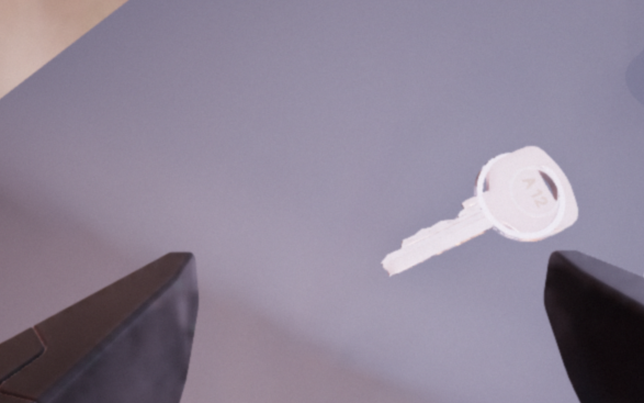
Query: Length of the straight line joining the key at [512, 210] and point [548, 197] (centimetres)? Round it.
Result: 1 cm
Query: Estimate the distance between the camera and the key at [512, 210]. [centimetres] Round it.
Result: 18 cm
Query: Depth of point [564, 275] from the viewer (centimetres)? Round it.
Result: 10 cm
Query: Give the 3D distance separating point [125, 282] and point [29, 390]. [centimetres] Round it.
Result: 3 cm
